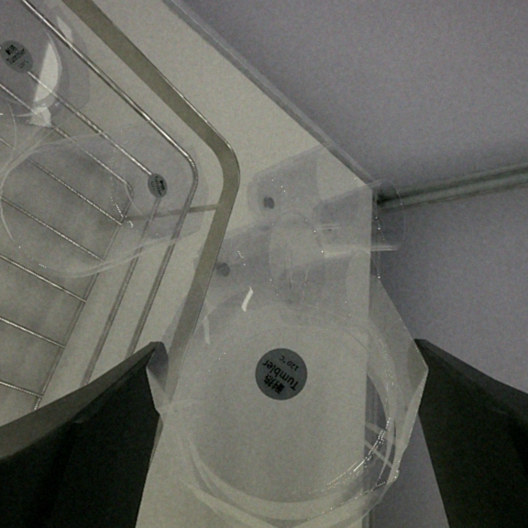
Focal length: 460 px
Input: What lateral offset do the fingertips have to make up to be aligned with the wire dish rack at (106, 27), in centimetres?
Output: From here, 8.7 centimetres left.
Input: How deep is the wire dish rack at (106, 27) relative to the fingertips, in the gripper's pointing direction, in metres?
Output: About 0.163 metres, forward only.
